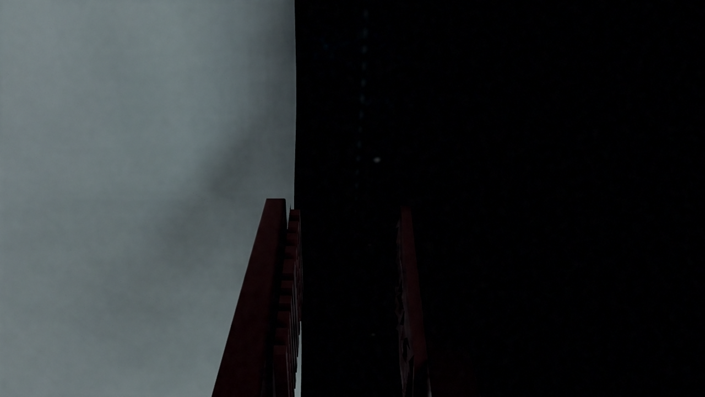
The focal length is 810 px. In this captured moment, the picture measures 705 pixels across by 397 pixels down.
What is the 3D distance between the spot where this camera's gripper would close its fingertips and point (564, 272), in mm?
46

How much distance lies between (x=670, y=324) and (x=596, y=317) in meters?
0.017

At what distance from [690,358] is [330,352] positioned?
0.082 metres

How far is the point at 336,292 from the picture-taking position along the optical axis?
0.170 m

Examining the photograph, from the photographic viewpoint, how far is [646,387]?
0.621ft

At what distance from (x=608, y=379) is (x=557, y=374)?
1.3 cm

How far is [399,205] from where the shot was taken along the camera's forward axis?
0.158m

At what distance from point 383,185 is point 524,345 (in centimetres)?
5.4

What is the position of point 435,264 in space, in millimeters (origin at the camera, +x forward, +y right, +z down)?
(141, 15, 12)

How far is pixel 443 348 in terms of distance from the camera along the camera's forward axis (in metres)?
0.123

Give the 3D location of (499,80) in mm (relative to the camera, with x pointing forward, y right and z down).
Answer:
(143, 26, -21)

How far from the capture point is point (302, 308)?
174mm

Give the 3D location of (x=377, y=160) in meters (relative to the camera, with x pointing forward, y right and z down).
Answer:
(0.152, 0.005, -0.007)

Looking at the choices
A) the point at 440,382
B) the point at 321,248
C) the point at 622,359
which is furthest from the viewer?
the point at 622,359

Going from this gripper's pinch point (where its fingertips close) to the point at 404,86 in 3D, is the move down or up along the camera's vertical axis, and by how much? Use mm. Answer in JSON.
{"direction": "up", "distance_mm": 30}

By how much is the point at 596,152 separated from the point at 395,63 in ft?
0.139

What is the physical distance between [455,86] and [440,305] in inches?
1.56

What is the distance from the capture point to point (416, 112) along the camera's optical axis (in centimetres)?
14.7

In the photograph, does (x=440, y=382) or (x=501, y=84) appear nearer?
(x=440, y=382)

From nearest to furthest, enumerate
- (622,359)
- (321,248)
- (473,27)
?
1. (473,27)
2. (321,248)
3. (622,359)

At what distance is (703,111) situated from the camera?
5.79 inches

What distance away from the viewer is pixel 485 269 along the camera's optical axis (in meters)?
0.167

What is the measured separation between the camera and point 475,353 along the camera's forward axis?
0.594 ft

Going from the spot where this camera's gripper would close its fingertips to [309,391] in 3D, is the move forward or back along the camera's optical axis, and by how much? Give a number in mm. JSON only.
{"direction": "forward", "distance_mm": 22}

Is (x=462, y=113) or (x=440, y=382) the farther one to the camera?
(x=462, y=113)

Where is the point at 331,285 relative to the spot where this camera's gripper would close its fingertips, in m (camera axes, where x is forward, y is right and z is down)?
(0.005, -0.004, 0.009)

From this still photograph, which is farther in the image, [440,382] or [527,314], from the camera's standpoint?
[527,314]
